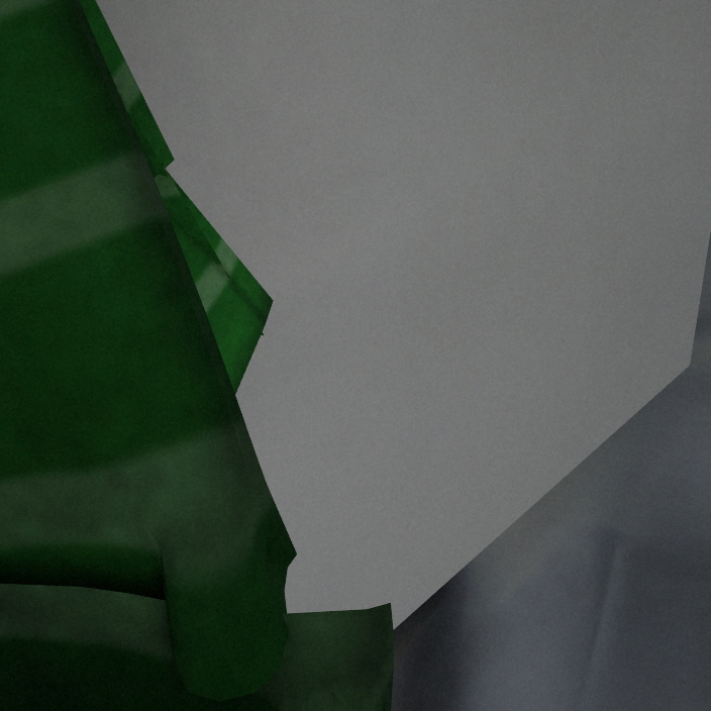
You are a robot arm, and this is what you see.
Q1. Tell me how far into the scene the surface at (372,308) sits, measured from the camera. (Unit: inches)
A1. 20.6 in

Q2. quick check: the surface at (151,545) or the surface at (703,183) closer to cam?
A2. the surface at (151,545)

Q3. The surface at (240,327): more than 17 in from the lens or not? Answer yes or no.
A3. no

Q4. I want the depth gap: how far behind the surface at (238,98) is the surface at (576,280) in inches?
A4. 11.3 in

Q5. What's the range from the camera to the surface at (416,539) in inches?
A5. 24.6 in

